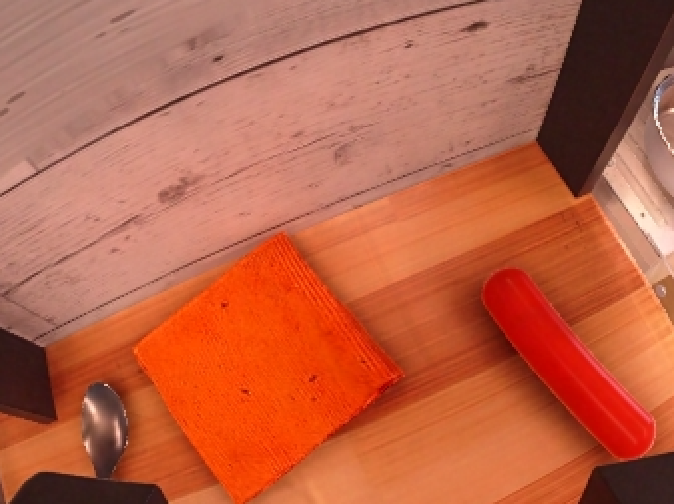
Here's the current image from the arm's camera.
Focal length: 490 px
The actual distance between the point at (102, 30) and the red hot dog at pixel (513, 283) is close to one hundred ninety millimetres.
The red hot dog at pixel (513, 283) sits two hundred twelve millimetres from the camera.
Between the point at (242, 80) and the spoon at pixel (108, 409), the one that comes first in depth is the point at (242, 80).
The orange folded cloth at pixel (244, 335) has a depth from the camera of two hundred thirty-four millimetres.
Of the point at (419, 353) and the point at (102, 30), the one sitting further away is the point at (419, 353).
